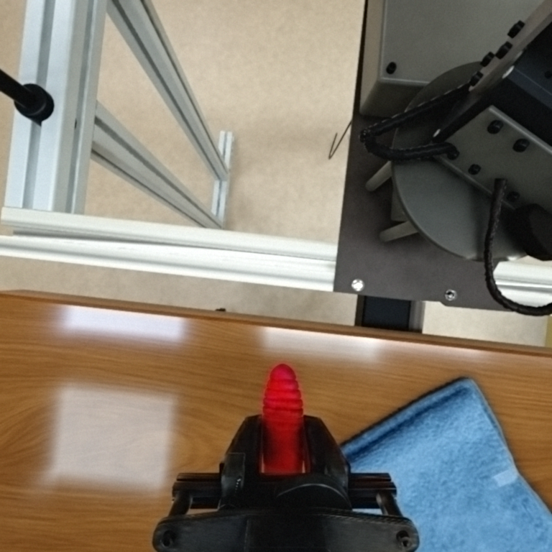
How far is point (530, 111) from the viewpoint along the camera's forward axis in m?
0.096

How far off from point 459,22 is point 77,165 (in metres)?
0.296

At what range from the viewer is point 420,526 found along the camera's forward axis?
0.225 meters

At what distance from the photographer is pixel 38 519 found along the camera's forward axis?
9.41 inches

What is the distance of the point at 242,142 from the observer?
34.59 inches

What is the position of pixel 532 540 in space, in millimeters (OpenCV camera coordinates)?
(207, 213, 226)

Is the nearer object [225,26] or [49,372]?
[49,372]

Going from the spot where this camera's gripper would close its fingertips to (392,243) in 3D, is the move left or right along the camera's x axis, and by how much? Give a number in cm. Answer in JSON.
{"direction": "right", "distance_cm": 8.4}

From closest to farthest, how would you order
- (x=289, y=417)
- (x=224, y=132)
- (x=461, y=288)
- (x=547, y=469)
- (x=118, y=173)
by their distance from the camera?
(x=289, y=417) < (x=461, y=288) < (x=547, y=469) < (x=118, y=173) < (x=224, y=132)

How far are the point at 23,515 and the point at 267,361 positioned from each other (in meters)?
0.245

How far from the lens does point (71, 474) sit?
239 mm

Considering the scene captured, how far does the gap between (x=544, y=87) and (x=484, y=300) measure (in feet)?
0.531

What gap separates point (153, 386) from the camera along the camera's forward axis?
0.783 feet

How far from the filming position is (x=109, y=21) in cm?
88.0

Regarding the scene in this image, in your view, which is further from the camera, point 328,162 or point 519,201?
point 328,162

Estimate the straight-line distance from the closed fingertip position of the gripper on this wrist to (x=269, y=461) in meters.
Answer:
0.018

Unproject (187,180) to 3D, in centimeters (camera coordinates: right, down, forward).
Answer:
(-27.5, -30.0, 87.9)

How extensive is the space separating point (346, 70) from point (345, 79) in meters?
0.027

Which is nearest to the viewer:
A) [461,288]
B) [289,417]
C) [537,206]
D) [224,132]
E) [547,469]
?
[537,206]

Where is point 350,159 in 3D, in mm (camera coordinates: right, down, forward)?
(56, -88, 212)

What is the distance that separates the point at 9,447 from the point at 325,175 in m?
0.876

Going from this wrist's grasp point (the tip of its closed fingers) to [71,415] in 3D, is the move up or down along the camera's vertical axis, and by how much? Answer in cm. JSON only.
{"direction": "down", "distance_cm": 2.4}

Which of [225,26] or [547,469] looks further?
[225,26]

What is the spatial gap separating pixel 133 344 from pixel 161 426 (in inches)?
2.89

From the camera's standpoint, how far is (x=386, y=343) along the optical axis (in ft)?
0.781

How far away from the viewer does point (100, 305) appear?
0.787 ft

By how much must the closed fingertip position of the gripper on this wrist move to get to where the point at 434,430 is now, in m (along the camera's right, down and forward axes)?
(0.122, 0.027, 0.051)
